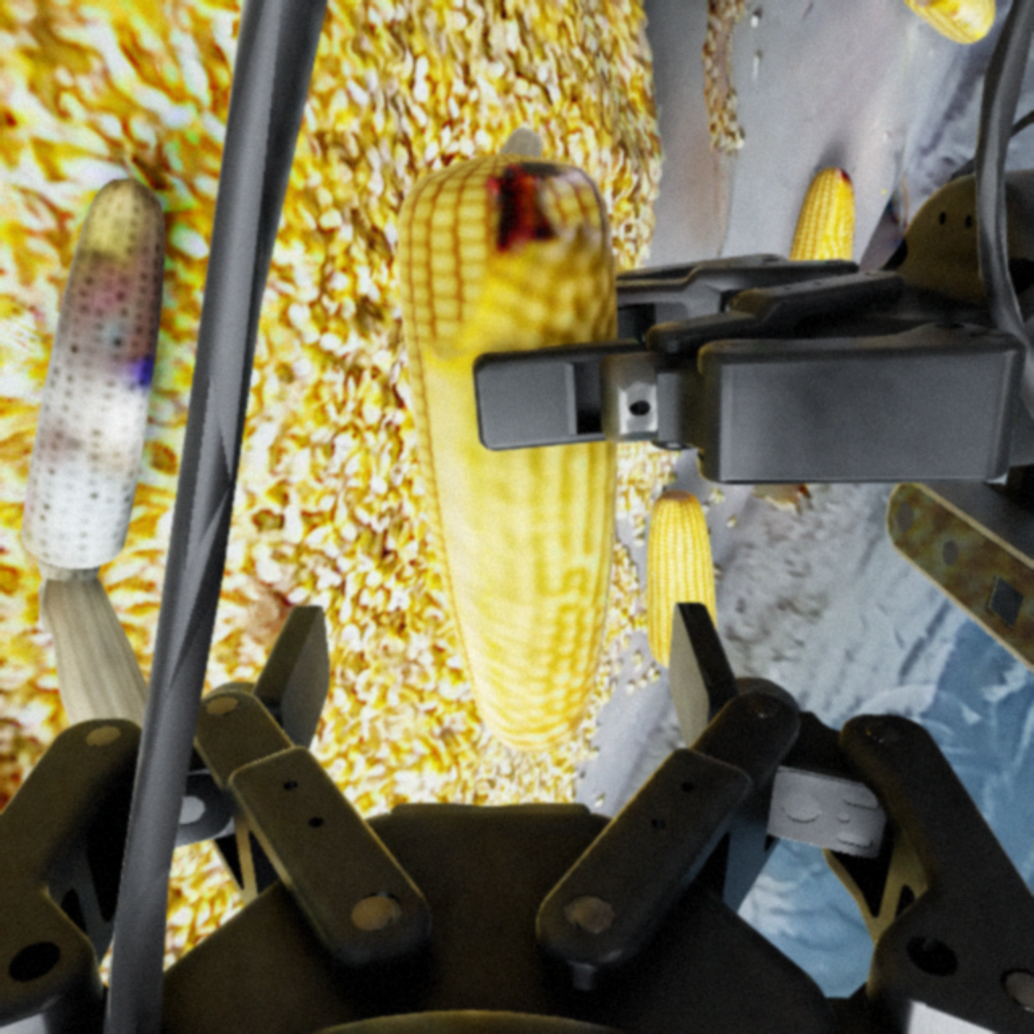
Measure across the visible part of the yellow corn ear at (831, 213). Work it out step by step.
Physical size ≈ 4.5 cm
Endpoints: (798, 213), (854, 213)
Size in the image = 854 - 798 = 56 px
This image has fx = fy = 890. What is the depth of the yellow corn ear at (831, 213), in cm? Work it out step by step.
Depth = focal length × physical size / size in the image = 890 × 4.5 / 56 = 71.5 cm
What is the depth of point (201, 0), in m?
0.288
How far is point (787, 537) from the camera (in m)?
0.804
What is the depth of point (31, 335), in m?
0.280
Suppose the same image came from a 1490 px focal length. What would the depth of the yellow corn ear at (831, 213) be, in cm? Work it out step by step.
Depth = focal length × physical size / size in the image = 1490 × 4.5 / 56 = 119.7 cm
